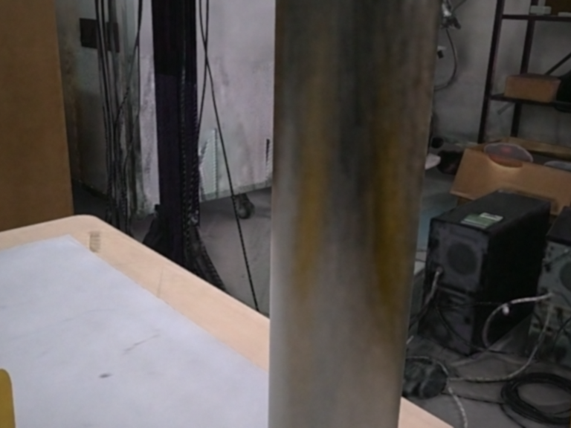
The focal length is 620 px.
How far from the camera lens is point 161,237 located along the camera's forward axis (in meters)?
1.58

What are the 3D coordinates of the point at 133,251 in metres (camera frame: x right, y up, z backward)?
(-0.173, -0.043, -0.700)

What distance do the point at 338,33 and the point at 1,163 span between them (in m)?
2.02

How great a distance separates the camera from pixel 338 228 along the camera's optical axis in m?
0.07

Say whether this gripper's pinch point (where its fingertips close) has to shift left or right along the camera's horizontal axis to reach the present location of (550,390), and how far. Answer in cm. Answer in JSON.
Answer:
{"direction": "right", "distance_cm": 63.9}

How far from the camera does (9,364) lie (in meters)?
0.45

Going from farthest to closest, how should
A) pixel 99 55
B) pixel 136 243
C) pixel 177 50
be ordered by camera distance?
pixel 177 50
pixel 99 55
pixel 136 243

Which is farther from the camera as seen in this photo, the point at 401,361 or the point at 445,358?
the point at 445,358

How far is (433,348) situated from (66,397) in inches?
55.84

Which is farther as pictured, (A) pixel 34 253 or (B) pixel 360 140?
(A) pixel 34 253

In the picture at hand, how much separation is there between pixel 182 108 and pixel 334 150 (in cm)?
128.8

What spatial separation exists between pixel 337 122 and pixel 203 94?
129.1 cm

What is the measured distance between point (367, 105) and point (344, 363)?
32 millimetres

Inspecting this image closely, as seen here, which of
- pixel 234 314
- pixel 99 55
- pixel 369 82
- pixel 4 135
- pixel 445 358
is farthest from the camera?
pixel 4 135

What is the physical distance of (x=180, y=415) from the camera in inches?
15.82

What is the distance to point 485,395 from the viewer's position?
151.1 cm

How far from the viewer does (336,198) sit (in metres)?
0.07

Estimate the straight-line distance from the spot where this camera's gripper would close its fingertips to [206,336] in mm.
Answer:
416

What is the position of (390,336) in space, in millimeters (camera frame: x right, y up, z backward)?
(13, -15, -79)

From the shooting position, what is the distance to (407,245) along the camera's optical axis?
0.248ft

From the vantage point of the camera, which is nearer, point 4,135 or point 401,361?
point 401,361

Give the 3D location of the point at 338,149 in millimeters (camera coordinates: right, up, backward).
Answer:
(6, 7, -69)

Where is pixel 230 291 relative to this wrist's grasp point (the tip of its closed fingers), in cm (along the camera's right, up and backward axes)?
(-17.5, -21.9, -187.9)

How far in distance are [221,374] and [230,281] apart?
5.257ft

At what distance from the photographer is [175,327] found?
507 mm

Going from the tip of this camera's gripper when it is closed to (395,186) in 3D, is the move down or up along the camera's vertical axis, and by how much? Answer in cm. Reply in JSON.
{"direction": "up", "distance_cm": 3.1}

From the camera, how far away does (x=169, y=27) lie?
4.698 feet
